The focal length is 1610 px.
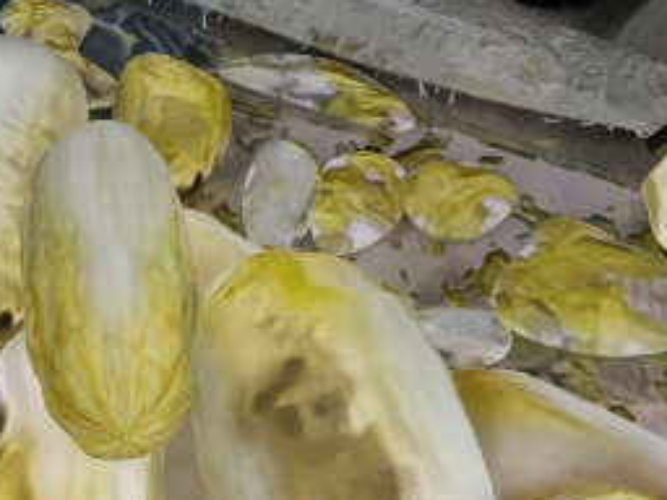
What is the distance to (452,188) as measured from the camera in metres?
0.727

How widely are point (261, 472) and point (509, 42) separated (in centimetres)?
33.2

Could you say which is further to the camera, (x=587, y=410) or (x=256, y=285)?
(x=587, y=410)

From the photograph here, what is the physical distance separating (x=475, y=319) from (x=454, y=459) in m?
0.182

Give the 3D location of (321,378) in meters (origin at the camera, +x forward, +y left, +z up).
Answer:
(0.510, 0.004, -0.041)

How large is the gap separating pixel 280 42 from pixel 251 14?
2.2 centimetres

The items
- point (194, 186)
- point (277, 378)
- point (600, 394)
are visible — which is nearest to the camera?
point (277, 378)

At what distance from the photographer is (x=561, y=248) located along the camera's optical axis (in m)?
0.709

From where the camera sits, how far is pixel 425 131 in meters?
0.764

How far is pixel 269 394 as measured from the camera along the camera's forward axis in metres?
0.512

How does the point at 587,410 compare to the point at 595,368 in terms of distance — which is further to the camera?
the point at 595,368

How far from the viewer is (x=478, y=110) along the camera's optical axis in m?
0.776

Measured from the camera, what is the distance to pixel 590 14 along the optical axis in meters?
1.104

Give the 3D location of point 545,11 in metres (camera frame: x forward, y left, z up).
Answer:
(1.134, -0.148, 0.167)

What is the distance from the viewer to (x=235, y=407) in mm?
517

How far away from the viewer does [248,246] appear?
0.630 metres
